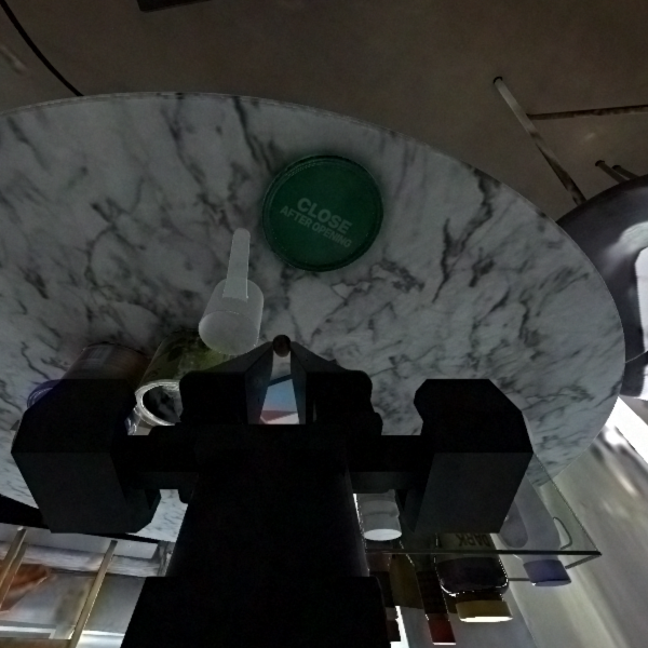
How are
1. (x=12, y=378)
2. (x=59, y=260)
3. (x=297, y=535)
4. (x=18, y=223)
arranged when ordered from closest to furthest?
(x=297, y=535) < (x=18, y=223) < (x=59, y=260) < (x=12, y=378)

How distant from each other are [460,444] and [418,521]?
0.039 meters

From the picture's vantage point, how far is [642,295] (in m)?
0.697

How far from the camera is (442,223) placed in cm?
21.6

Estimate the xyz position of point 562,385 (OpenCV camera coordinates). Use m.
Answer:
(0.270, 0.065, 0.369)

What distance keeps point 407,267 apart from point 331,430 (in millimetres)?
176

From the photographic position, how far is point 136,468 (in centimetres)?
10.7

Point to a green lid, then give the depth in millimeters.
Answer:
(313, 201), 191 millimeters

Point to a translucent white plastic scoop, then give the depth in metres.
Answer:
(223, 316), 0.249 metres

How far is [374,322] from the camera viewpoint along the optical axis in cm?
28.1

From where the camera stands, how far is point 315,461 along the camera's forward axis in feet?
0.308

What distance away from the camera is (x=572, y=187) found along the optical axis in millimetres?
570

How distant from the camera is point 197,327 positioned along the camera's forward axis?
269 mm

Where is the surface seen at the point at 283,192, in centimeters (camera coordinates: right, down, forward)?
(-2.8, -9.1, 18.5)

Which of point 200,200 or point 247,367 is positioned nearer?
point 247,367

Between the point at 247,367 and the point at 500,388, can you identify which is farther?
the point at 500,388

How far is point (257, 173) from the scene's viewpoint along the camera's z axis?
7.03 inches

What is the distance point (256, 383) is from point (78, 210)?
0.620ft

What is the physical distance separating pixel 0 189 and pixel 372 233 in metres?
0.268
